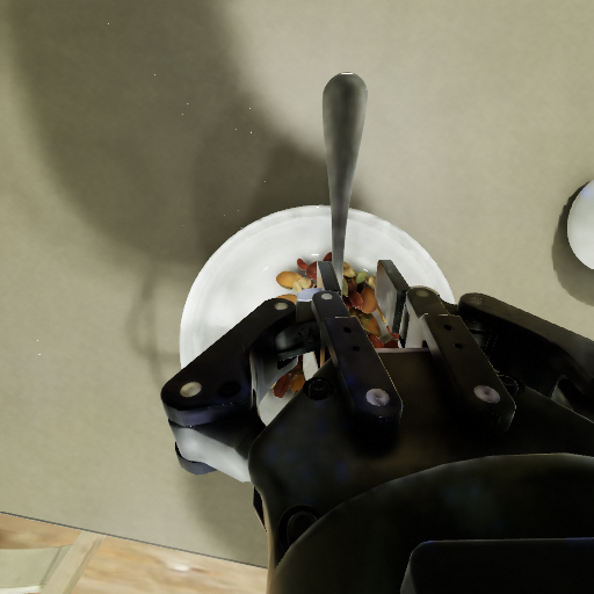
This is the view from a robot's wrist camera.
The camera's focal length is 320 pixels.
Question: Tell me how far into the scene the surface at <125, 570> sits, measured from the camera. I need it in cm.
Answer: 131.5cm

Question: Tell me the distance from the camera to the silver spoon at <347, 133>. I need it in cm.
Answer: 15.4cm

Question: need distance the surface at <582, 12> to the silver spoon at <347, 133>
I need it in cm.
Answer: 22.8cm

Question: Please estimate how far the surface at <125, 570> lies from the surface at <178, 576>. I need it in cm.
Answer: 21.6cm

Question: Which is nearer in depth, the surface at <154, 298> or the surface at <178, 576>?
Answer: the surface at <154, 298>

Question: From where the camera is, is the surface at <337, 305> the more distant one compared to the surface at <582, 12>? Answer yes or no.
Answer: no

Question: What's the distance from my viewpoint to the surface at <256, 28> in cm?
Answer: 22.6cm

